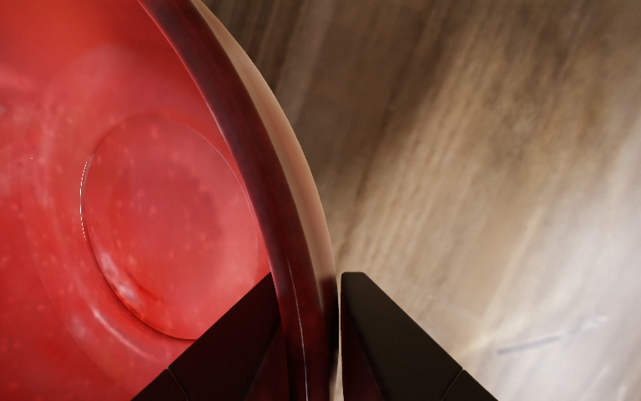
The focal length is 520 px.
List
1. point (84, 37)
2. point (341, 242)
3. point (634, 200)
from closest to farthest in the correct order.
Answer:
point (84, 37)
point (634, 200)
point (341, 242)

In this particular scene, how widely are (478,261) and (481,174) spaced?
0.03m

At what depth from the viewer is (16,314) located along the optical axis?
0.557 ft

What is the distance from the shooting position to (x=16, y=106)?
155 mm

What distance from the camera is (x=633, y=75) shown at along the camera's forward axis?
5.92 inches

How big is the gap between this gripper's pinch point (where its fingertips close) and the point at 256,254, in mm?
45

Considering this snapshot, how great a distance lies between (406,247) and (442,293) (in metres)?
0.02

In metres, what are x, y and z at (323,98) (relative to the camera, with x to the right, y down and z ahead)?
(0.001, -0.038, 0.194)

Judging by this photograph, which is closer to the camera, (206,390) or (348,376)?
(206,390)

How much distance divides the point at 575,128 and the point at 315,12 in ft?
0.32

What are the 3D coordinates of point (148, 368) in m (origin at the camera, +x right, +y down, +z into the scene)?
(-0.054, 0.053, 0.163)

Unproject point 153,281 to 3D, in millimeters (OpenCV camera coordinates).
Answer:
(-51, 25, 159)

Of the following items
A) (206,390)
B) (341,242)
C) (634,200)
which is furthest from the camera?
(341,242)

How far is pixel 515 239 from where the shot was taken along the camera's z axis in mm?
175

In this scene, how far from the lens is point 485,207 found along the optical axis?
177mm

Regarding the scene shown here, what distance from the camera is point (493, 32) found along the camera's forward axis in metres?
0.16

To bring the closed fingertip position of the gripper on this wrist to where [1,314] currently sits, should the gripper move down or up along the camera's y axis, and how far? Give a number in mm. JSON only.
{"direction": "down", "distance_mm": 19}

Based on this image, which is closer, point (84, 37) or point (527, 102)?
point (84, 37)

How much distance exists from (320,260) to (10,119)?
127 millimetres

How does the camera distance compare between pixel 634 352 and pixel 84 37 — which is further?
pixel 634 352

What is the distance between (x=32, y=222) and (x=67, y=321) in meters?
0.03

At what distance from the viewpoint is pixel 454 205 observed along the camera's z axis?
7.14 inches

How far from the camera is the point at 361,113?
0.619 ft

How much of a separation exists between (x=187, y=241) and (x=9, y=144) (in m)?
0.07

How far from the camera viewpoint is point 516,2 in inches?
6.27

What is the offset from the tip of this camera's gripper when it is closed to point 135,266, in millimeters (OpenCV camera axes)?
(-56, 2, 66)

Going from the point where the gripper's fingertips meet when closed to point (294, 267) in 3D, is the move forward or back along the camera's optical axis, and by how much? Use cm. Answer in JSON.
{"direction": "back", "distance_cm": 2.9}
